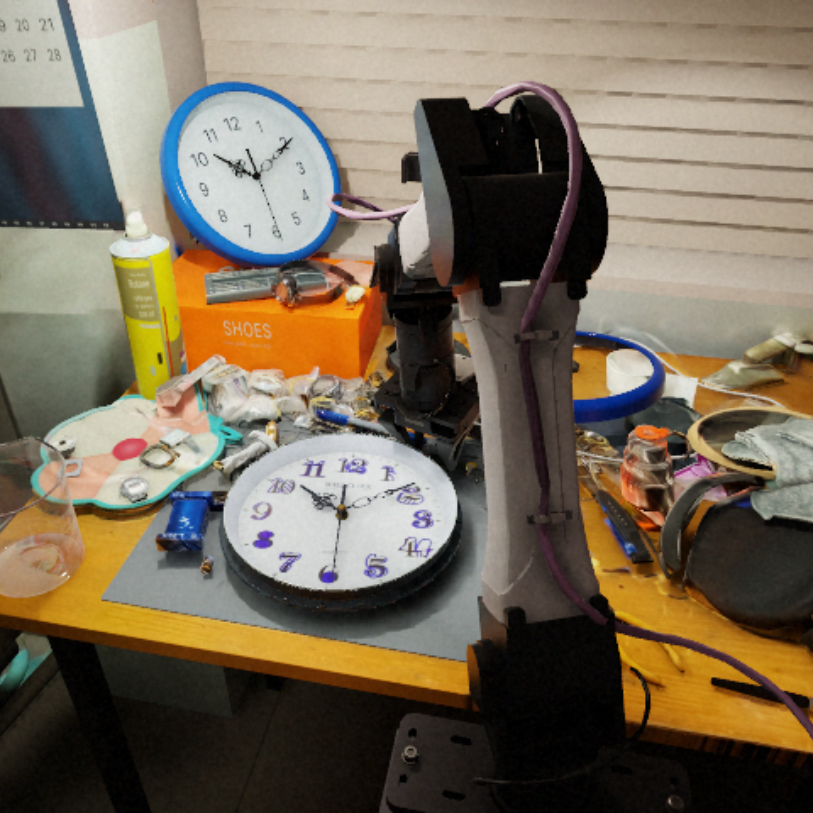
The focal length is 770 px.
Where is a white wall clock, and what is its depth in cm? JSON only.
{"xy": [290, 549], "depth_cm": 70.3}
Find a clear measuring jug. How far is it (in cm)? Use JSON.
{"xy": [39, 549], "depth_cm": 68.3}
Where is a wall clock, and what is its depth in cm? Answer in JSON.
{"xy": [273, 180], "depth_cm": 106.6}
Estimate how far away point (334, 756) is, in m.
1.512
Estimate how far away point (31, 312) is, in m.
1.091
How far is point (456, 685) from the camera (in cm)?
63.6
